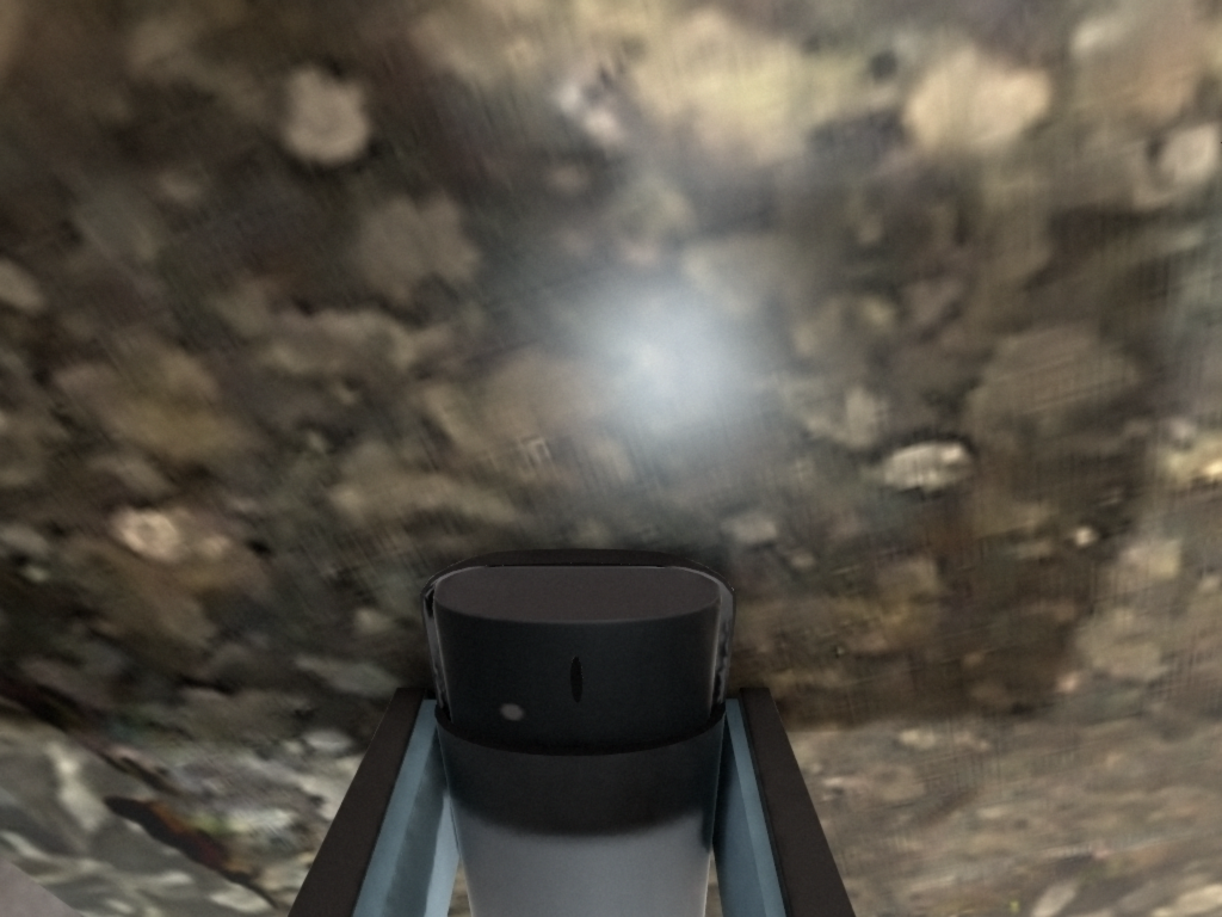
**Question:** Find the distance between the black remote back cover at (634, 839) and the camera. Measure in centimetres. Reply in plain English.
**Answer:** Measured from the camera, the black remote back cover at (634, 839) is 8.9 centimetres away.

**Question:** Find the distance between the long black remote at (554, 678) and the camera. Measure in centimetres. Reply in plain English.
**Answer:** Measured from the camera, the long black remote at (554, 678) is 7.7 centimetres away.

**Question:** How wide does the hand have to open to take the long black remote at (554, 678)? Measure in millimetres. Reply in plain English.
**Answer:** The long black remote at (554, 678) measures 25 millimetres across.

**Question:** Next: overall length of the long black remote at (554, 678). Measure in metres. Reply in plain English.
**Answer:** The longest side of the long black remote at (554, 678) is approximately 0.038 metres.

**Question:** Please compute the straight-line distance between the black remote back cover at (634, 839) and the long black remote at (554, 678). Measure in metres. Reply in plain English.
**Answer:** Taking depth into account, the black remote back cover at (634, 839) and the long black remote at (554, 678) are 0.030 metres apart.

